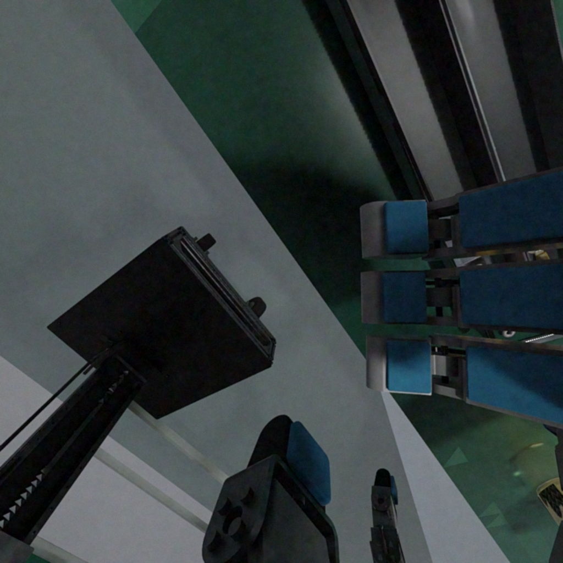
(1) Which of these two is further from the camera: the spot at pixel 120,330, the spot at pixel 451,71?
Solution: the spot at pixel 120,330
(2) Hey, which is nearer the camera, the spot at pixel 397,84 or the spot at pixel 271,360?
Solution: the spot at pixel 397,84
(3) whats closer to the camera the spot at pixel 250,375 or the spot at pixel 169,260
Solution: the spot at pixel 169,260
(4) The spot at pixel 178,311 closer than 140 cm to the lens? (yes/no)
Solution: yes
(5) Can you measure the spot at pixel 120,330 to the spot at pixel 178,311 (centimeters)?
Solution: 23.3 cm
